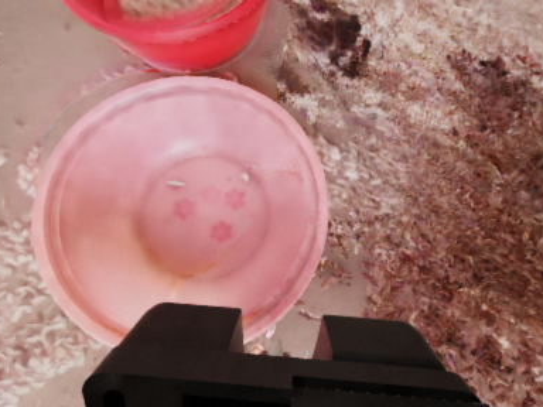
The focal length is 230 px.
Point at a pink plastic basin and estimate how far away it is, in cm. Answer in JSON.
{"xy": [272, 222], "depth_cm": 39.8}
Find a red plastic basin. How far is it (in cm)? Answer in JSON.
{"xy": [232, 31], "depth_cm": 36.4}
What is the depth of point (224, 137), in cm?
39.8
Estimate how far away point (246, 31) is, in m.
0.398
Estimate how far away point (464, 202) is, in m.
0.394
